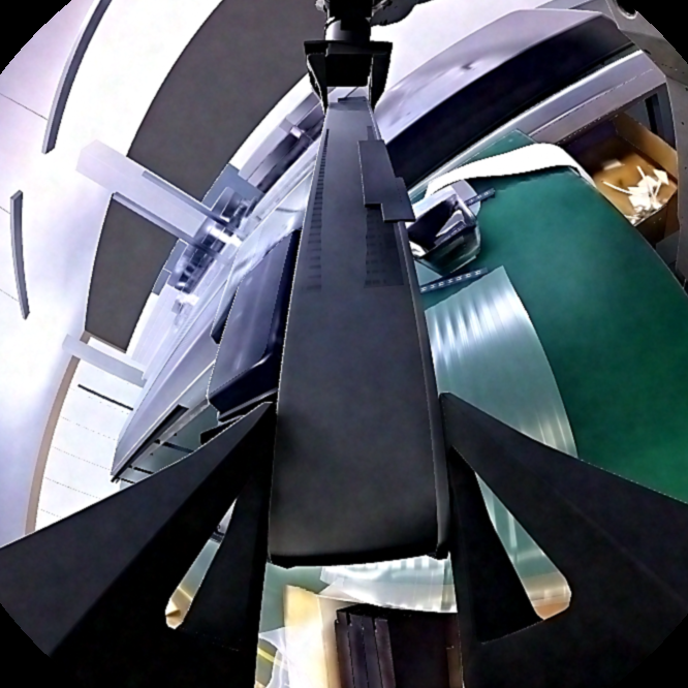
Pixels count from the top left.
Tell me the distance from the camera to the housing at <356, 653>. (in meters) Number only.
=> 0.385
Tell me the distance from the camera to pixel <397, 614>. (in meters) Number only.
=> 0.439
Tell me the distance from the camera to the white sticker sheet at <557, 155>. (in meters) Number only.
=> 0.401
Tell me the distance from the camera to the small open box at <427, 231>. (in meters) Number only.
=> 0.568
